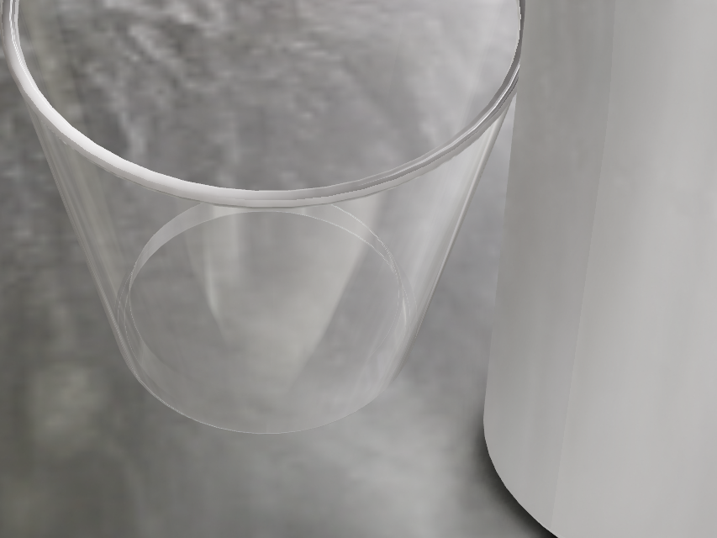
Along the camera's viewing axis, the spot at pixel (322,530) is 49.3 centimetres out.
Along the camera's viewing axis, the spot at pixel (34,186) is 54.8 centimetres out.
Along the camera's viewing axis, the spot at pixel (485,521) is 49.6 centimetres out.
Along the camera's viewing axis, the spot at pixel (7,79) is 56.7 centimetres out.
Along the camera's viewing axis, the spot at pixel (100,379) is 51.5 centimetres out.
